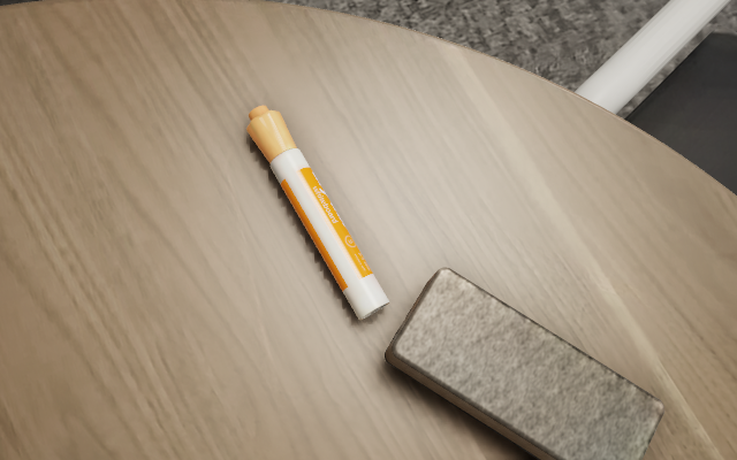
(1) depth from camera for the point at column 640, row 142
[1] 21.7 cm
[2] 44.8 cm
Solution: [2] 44.8 cm
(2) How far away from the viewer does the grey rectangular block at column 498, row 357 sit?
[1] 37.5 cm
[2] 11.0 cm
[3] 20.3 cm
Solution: [1] 37.5 cm
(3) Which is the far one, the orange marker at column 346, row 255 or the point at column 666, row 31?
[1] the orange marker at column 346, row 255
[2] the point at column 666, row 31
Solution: [2] the point at column 666, row 31
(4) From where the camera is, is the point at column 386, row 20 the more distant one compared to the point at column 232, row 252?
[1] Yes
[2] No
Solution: [1] Yes
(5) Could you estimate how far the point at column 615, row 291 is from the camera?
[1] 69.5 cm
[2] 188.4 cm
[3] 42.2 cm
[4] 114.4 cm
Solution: [3] 42.2 cm
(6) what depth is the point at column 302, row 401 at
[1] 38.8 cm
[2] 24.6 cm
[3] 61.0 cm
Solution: [1] 38.8 cm
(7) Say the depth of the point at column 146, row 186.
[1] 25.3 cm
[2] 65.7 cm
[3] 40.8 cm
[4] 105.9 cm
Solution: [3] 40.8 cm
